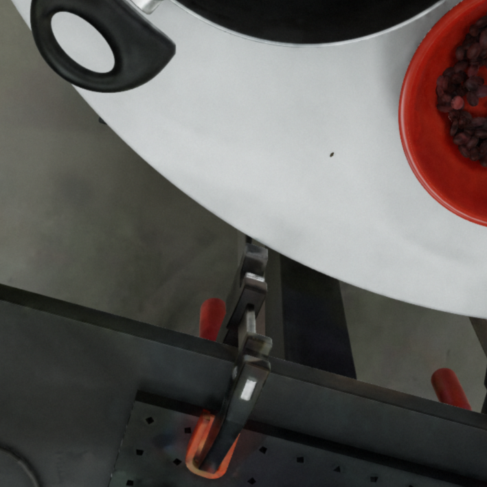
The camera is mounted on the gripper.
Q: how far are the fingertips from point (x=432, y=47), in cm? 43.0 cm
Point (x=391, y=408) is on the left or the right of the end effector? right
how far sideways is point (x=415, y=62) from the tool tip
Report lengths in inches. 4.0 in to the right
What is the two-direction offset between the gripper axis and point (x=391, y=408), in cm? 9.4 cm to the right; 21.2 cm down
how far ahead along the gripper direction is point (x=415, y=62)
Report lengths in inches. 15.4 in
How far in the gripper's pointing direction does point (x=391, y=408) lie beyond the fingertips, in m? 0.380 m
